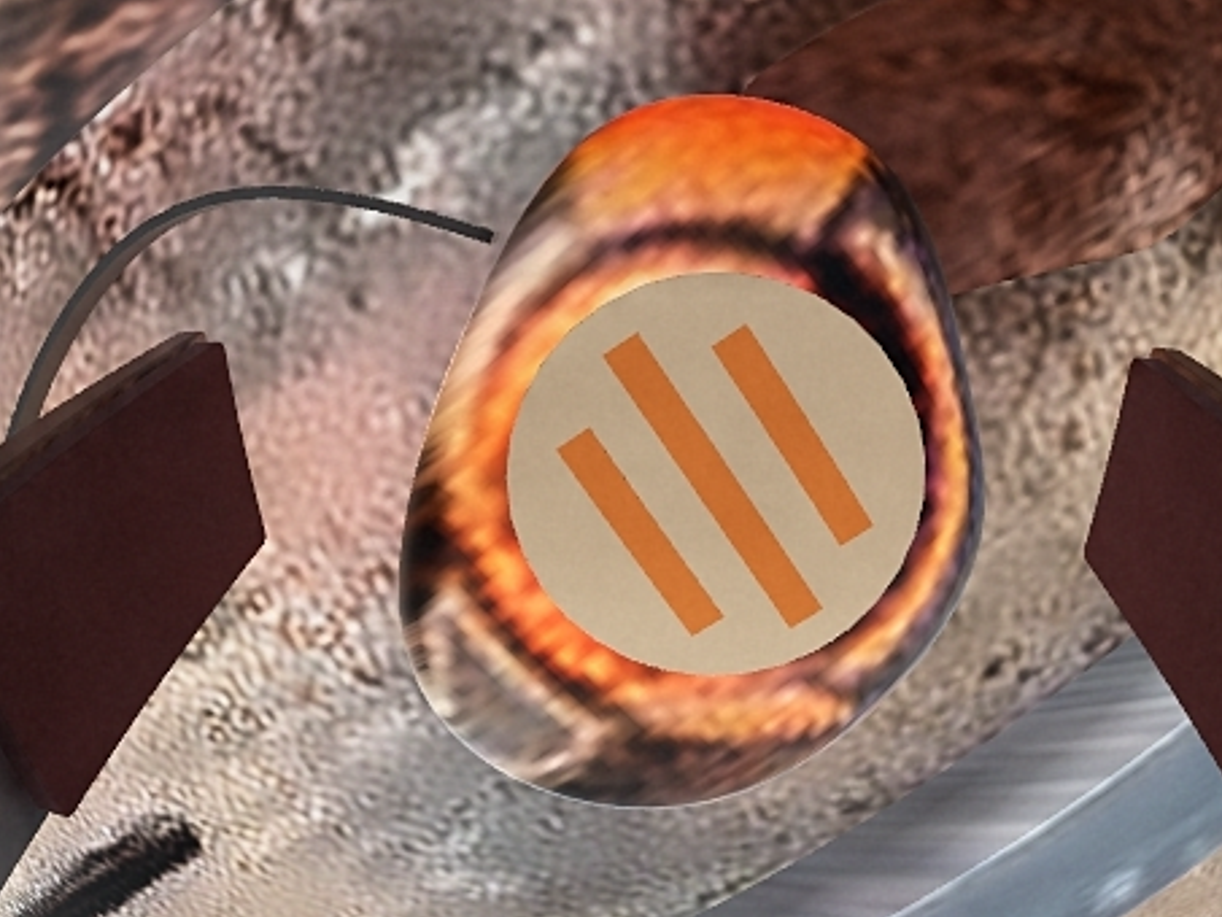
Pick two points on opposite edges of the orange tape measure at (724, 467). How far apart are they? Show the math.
True size ≈ 5.9 cm
Edges: (445, 374), (976, 551)
Size in pixels = √((976 − 445)² + (551 − 374)²) = 560 px
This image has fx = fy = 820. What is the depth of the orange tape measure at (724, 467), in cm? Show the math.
Distance = focal length × true size ÷ size in pixels = 820 × 5.9 ÷ 560 = 8.6 cm
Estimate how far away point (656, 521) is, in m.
0.081
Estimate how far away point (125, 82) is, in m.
0.100
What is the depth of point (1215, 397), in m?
0.061
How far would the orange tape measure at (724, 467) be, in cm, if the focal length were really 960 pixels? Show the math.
Distance = focal length × true size ÷ size in pixels = 960 × 5.9 ÷ 560 = 10.1 cm
